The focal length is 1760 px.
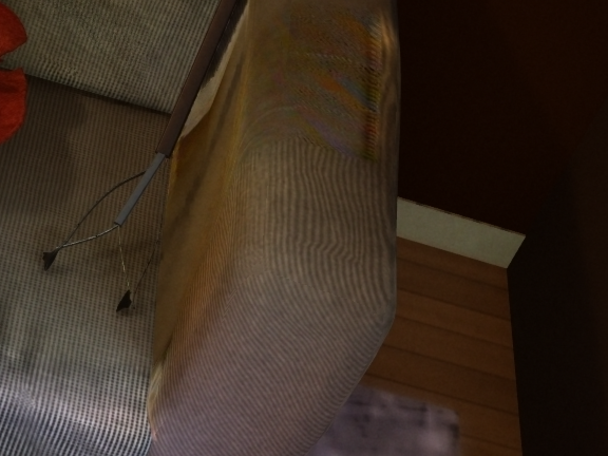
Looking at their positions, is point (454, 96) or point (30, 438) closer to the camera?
point (30, 438)

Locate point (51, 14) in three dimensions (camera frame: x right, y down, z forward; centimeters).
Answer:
(-35.9, -30.4, 250.4)

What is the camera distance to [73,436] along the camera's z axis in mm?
2138

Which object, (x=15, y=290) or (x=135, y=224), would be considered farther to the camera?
(x=135, y=224)

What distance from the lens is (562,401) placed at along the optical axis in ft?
9.725

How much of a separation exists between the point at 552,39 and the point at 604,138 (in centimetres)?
20.0

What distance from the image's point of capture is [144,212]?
2.467 m

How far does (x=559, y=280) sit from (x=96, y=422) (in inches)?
48.54

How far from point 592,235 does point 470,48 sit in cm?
39.5

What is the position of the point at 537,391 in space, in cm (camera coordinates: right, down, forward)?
(41.0, 28.6, 308.8)

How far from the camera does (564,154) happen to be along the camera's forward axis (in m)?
3.257

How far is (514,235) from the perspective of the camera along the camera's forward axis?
3.382 m

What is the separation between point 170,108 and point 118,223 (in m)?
0.363

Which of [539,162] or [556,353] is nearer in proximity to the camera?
[556,353]

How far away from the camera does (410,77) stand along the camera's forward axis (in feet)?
10.345

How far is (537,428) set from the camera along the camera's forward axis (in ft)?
9.968

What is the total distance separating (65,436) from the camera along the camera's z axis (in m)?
2.138

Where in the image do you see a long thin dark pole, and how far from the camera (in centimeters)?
[172, 134], 235.5 centimeters
